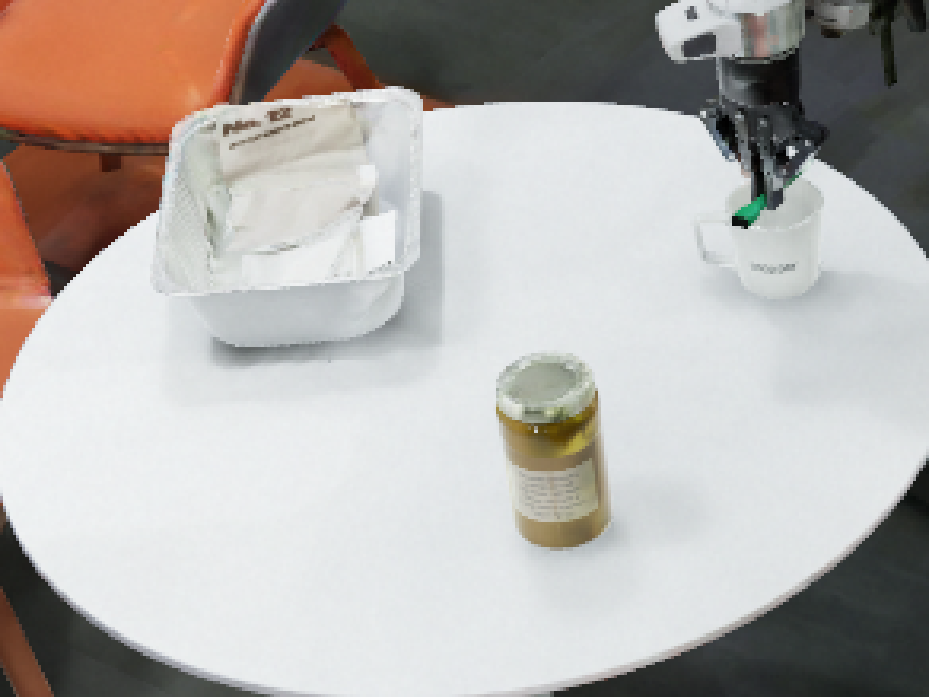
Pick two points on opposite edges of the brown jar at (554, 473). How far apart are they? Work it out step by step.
True size ≈ 8.7 cm
Opposite edges: (506, 481), (607, 465)
Size in the image = sqrt((607 - 506)^2 + (481 - 465)^2) = 102 px
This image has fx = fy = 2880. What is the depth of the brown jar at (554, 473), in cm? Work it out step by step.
Depth = focal length * true size / size in the image = 2880 * 8.7 / 102 = 245.6 cm
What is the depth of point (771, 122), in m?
2.622
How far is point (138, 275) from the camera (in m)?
2.905
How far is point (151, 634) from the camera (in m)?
2.469
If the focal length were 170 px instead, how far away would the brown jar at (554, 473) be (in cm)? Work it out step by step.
Depth = focal length * true size / size in the image = 170 * 8.7 / 102 = 14.5 cm
